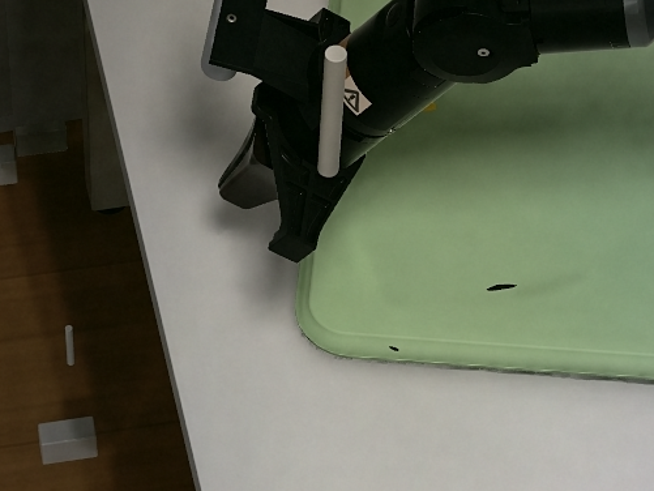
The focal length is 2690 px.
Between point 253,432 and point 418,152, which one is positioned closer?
point 253,432

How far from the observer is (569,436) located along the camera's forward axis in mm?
1577

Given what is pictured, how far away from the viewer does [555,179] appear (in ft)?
5.461

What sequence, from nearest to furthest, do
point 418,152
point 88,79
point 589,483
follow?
point 589,483 → point 418,152 → point 88,79

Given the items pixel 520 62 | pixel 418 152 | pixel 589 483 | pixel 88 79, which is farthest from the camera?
pixel 88 79

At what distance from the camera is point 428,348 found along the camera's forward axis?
1.594 m

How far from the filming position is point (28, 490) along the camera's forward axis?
241.4 cm

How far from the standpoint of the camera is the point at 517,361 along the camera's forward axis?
1.593 m

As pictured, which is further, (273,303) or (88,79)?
(88,79)

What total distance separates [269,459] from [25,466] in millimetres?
905

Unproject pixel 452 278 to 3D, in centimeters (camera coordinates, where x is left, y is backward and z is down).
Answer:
(-7.5, -161.8, 2.0)

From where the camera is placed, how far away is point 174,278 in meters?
1.634

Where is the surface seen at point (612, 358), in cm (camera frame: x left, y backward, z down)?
(-16.9, -158.8, 6.7)

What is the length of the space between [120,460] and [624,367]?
3.050 feet

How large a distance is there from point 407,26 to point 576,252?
264 millimetres

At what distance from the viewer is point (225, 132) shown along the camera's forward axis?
5.591 ft

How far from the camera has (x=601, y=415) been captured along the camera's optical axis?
1.587 meters

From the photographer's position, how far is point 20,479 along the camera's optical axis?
2.421m

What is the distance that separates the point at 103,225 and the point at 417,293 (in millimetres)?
1022

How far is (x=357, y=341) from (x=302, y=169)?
13.8 centimetres

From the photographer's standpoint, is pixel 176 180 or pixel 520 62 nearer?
pixel 520 62

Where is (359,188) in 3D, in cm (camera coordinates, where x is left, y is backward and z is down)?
(-2.0, -165.9, -3.5)

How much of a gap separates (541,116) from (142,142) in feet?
0.824
